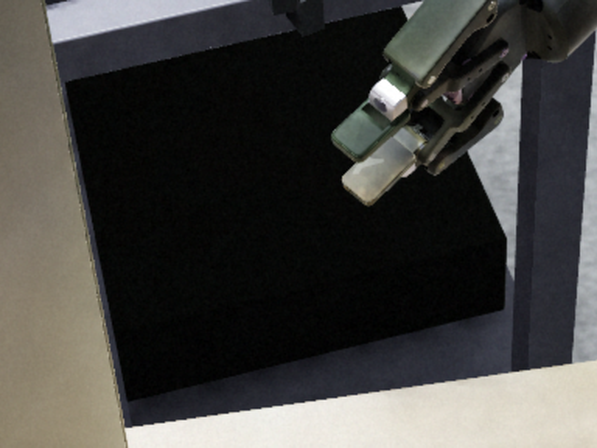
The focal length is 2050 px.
Q1. Tell me whether pixel (67, 73) is closer to the camera than pixel (182, 251).
A1. Yes

Q2. Depth to pixel (347, 333), please.
A2. 1.83 metres

Q3. Distance from camera to pixel (481, 193): does it exceed 1 metre?
A3. Yes

Q4. How far into the scene is pixel (408, 58), counting from the camera?
A4. 1.03 metres

Q5. Distance of pixel (330, 371) from the lens?
A5. 1.83 metres

